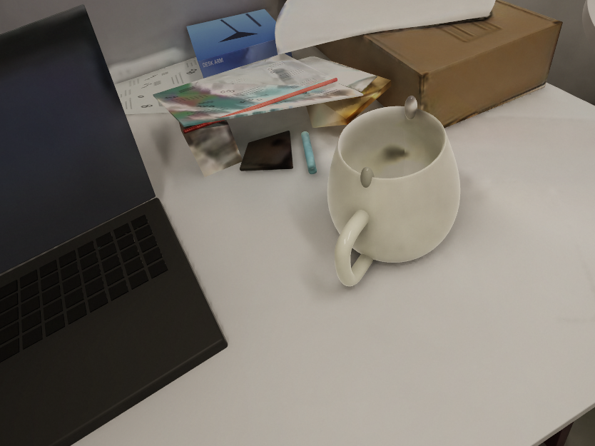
Operator: which is deeper the white mug at (404, 167) or the dark flat square at (272, 150)
Use a full sentence.
Robot: Ranking the white mug at (404, 167) and the dark flat square at (272, 150) by depth, the farther comes out as the dark flat square.
Operator: Would you say the white paper envelope at (316, 14) sits under 100 centimeters away from the camera? (Y/N)
Robot: Y
Operator: Who is nearer to the camera, the point at (215, 11) or the point at (417, 297)? Use a full sentence.
Robot: Out of the point at (215, 11) and the point at (417, 297), closest to the camera is the point at (417, 297).
Operator: Tell me the depth offset from the point at (148, 297) to the point at (456, 15). Use a full sentence.
Robot: The range offset of the point at (456, 15) beyond the point at (148, 297) is 9.5 centimeters.
Operator: Depth order question: does the point at (217, 26) come after the point at (21, 48) going away from the camera? (Y/N)
Robot: Y
Operator: Please determine how far apart the point at (456, 15) and the dark flat square at (272, 150) are. Use a full sentence.
Robot: A straight line from the point at (456, 15) to the dark flat square at (272, 150) would be 27.5 centimeters long.
Operator: Tell me the distance from the viewpoint to the point at (179, 21). Use a full sentence.
Robot: From the viewpoint of this photo, the point at (179, 21) is 69.4 centimeters away.
